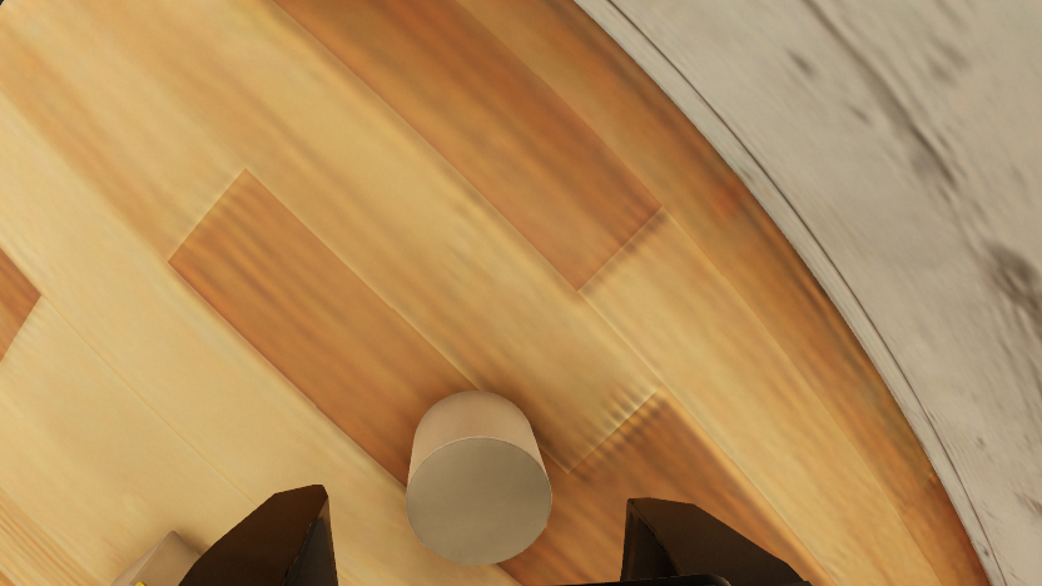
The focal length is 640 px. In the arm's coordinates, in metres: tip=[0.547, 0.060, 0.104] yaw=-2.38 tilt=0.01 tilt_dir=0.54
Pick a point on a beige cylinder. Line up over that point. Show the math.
Beige cylinder: at (490, 481)
Spot straight below the gripper: (483, 525)
Error right in the image: about 0.000 m
Error up in the image: about 0.009 m
Image right, in the arm's axes = (cos(yaw), sin(yaw)) = (cos(-2.38), sin(-2.38)) = (-0.724, -0.690)
Image up, in the arm's axes = (-sin(yaw), cos(yaw)) = (0.690, -0.724)
Move = error right * image right + error up * image up = 0.000 * (-0.724, -0.690) + 0.009 * (0.690, -0.724) = (0.006, -0.007) m
New position = tip + move = (0.547, 0.060) + (0.006, -0.007) = (0.553, 0.053) m
Length of the move = sqrt(0.006^2 + (-0.007)^2) = 0.009 m
Already lined up (within 0.02 m)? 0.009 < 0.02, so yes
